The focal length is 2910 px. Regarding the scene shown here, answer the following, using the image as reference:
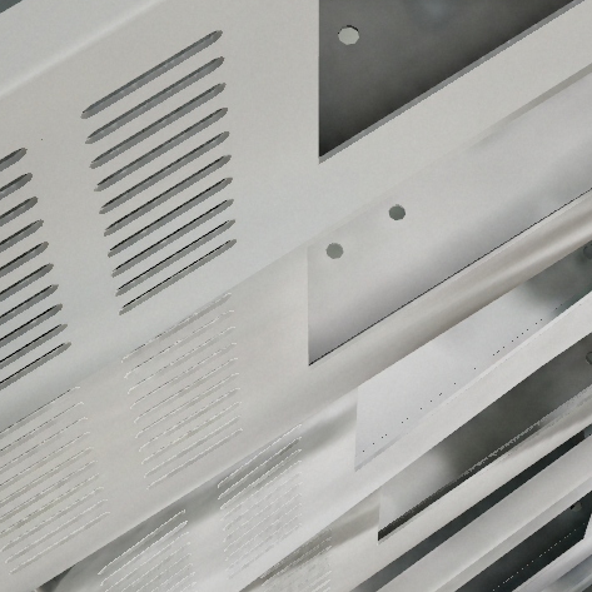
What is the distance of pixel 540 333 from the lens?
66.6 centimetres

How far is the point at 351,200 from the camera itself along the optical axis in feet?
1.500

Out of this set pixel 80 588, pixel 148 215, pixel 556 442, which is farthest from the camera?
pixel 556 442

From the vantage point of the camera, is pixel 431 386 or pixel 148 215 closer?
pixel 148 215

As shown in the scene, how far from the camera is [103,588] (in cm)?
58.9

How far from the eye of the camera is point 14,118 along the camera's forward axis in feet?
1.170

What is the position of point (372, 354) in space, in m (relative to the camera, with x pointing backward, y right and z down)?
(-0.557, 0.015, 0.011)

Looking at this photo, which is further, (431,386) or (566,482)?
(566,482)

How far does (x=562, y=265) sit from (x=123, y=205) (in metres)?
0.310

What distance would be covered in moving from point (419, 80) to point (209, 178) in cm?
6.8

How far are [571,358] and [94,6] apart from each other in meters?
0.470

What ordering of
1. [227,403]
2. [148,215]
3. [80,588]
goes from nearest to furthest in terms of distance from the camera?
[148,215] → [227,403] → [80,588]

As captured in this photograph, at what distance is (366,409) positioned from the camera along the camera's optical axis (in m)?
0.686

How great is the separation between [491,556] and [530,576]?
10.6 cm

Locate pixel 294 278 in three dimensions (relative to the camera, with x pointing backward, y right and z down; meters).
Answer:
(-0.492, 0.000, -0.003)

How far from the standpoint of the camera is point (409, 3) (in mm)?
475

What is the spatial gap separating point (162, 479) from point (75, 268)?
0.143 metres

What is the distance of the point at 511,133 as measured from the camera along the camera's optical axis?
589 millimetres

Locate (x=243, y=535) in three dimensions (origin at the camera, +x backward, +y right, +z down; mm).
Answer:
(-634, -11, 52)

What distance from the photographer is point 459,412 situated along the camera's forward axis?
2.205 feet

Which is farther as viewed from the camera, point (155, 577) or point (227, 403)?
point (155, 577)

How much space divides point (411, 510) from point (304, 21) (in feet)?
1.378

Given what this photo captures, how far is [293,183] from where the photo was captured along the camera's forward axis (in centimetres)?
43.5
